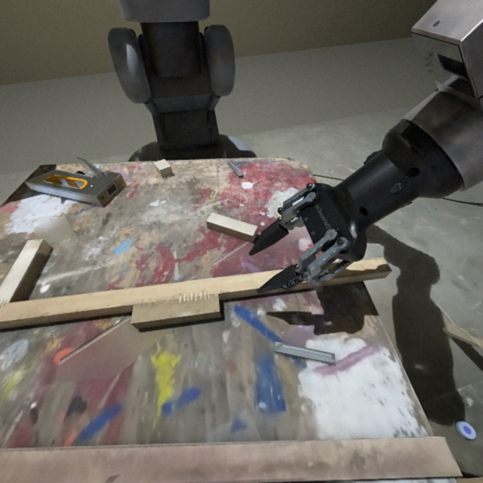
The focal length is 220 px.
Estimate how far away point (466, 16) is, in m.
0.10
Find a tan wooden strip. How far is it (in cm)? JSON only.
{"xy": [163, 297], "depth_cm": 28.0}
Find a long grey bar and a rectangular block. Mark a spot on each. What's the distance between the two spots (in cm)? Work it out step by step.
Long grey bar: pixel (314, 357), depth ≈ 25.1 cm
Rectangular block: pixel (239, 227), depth ≈ 35.9 cm
Difference in the image plane ≈ 17.7 cm
Depth difference = 35.9 - 25.1 = 10.8 cm
Total distance = sqrt(difference in the image plane^2 + depth difference^2) = sqrt(17.7^2 + 10.8^2) = 20.7 cm
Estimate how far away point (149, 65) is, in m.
0.54
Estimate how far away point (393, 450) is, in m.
0.20
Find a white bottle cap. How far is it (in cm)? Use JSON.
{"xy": [470, 432], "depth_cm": 54.5}
